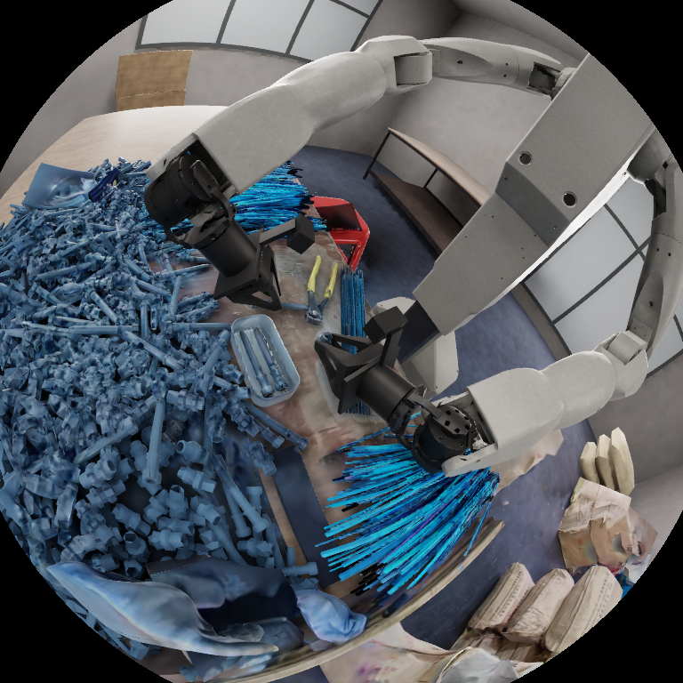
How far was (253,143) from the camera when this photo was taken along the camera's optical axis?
202 millimetres

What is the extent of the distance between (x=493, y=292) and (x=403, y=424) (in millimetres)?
434

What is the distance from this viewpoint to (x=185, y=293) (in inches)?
14.31

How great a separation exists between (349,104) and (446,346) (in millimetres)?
981

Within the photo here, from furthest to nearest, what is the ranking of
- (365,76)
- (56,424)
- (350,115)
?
(350,115)
(365,76)
(56,424)

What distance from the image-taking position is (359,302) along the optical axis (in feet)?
1.541

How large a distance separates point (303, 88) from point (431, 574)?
58.3 centimetres

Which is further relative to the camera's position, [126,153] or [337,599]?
[126,153]

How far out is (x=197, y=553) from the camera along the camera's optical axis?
17.2 cm

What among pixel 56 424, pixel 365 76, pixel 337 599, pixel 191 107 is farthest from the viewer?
pixel 191 107

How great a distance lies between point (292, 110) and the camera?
201mm

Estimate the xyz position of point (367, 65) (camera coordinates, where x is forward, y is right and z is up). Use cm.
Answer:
(20.6, 3.4, 36.2)

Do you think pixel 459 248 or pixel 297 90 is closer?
pixel 297 90

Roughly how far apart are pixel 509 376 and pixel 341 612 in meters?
0.333

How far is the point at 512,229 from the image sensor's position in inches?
18.35

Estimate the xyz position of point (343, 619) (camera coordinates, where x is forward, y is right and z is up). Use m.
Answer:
(0.160, 0.002, -0.284)

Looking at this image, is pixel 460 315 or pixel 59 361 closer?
pixel 59 361

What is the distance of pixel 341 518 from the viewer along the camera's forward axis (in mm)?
288

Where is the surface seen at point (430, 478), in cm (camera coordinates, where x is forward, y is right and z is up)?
(30.3, 11.9, -18.2)

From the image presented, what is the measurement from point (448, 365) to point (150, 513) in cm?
111.1

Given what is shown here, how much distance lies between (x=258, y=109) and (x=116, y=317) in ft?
0.982

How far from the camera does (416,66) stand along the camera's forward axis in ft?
0.786

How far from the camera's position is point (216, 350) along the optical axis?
0.286 meters
